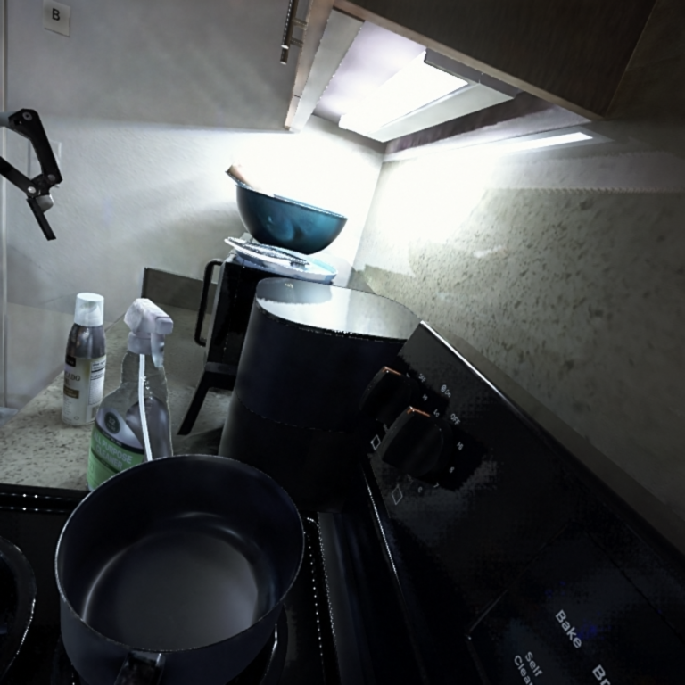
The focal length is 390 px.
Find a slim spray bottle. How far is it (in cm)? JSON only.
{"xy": [79, 342], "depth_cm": 57.0}
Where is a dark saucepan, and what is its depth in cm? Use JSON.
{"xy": [216, 548], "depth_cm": 41.6}
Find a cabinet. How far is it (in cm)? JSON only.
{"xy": [315, 30], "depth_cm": 39.4}
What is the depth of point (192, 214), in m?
1.146
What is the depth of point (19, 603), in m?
0.329
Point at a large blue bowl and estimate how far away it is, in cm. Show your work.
Location: (270, 218)
Edges: (238, 211), (337, 236)
Apparent size = √((337 − 238)² + (236 − 211)²) = 102 px
True size ≈ 24.8 cm
Distance = focal length × true size ÷ apparent size = 390 × 24.8 ÷ 102 = 94.8 cm
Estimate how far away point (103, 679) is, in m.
0.264
